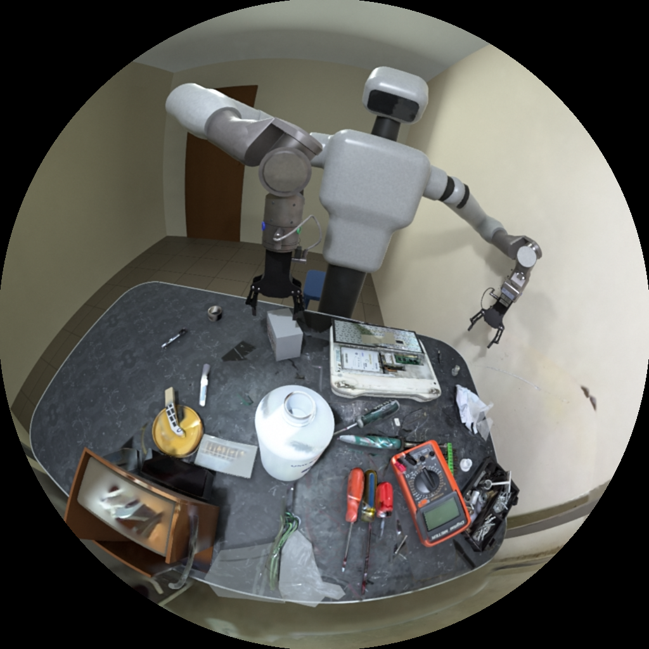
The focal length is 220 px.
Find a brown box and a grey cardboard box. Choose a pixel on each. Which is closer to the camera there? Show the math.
Brown box: pixel (189, 521), depth ~ 13.9 cm
Grey cardboard box: pixel (282, 343), depth ~ 46.4 cm
Compare the depths: 13.9 < 46.4
Answer: brown box
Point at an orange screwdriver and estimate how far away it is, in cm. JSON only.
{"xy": [358, 483], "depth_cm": 30.1}
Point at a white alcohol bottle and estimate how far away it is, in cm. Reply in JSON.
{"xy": [281, 424], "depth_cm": 20.0}
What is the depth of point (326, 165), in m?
0.45
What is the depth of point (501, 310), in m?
0.48
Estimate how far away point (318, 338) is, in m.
0.58
